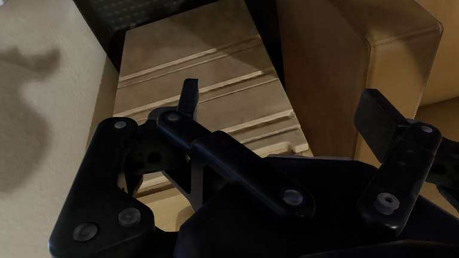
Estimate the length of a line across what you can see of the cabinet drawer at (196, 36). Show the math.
True span ≈ 38.2 cm
Opposite edges: (122, 59), (252, 19)
Span in the image = √((252 - 122)² + (59 - 19)²) = 136 px
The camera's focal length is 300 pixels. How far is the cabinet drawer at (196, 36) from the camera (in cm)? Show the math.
Distance = focal length · true span / span in the image = 300 · 38.2 / 136 = 84.3 cm
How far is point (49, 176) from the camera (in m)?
0.571
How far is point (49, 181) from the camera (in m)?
0.569
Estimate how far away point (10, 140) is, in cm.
50.3
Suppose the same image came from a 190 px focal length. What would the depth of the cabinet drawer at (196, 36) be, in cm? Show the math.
Distance = focal length · true span / span in the image = 190 · 38.2 / 136 = 53.4 cm
